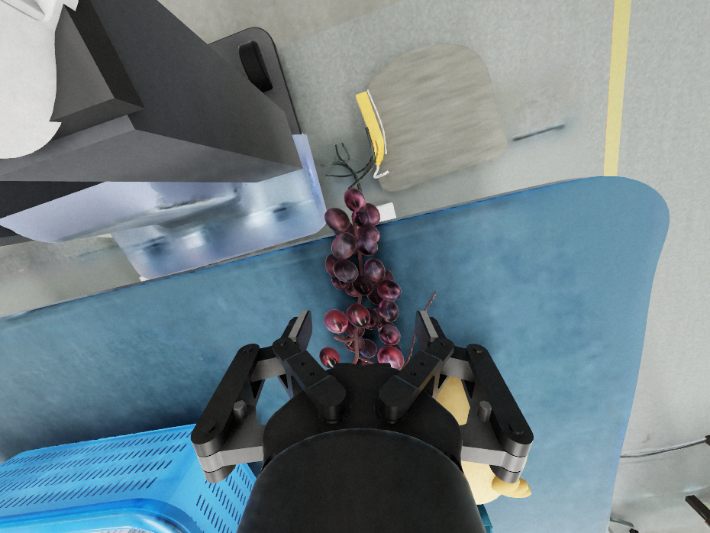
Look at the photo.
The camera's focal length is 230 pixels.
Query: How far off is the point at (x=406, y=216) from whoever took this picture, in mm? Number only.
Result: 207
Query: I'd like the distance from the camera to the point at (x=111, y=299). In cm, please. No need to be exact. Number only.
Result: 24
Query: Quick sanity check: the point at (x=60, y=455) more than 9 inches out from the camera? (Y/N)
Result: Y
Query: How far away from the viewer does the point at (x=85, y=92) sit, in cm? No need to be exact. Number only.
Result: 16
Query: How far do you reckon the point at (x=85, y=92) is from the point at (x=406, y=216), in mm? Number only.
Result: 234
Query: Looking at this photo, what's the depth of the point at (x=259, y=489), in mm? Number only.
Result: 66
